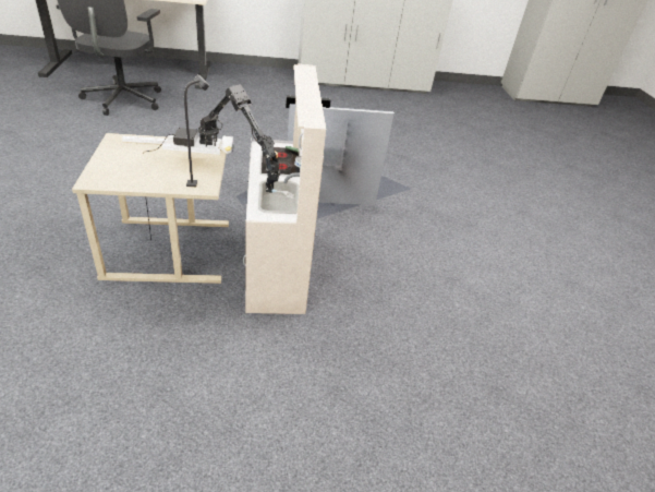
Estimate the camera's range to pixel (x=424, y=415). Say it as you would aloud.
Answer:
One hundred ninety-three centimetres
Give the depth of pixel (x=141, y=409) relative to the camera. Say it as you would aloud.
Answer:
One hundred eighty-two centimetres
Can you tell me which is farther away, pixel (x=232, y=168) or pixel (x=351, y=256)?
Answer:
Pixel (x=232, y=168)
